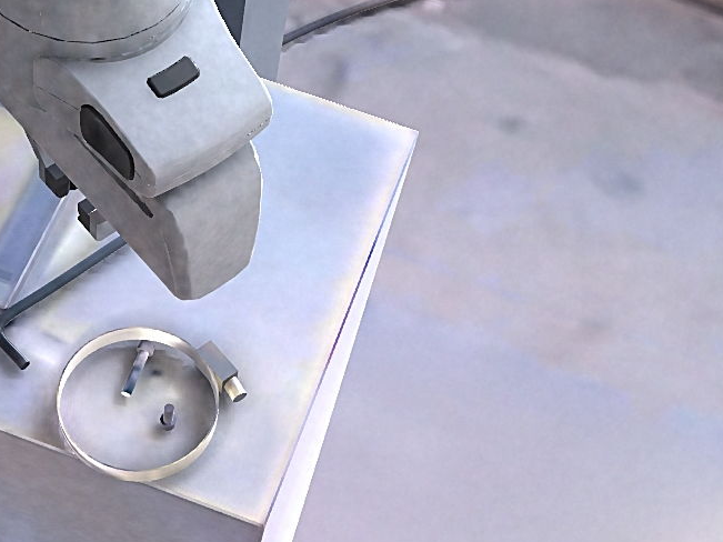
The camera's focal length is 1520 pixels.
To grasp the hose clamp, the gripper must open about 83 mm.
The camera sees the hose clamp at a depth of 755 mm.
